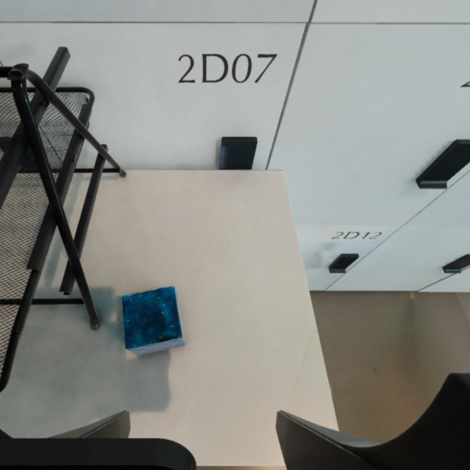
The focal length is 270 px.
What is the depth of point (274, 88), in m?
0.376
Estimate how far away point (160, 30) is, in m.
0.316
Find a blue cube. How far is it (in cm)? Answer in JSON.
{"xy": [145, 330], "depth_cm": 28.0}
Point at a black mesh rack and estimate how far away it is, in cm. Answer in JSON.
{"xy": [2, 187], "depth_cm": 18.5}
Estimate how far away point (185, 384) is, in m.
0.307
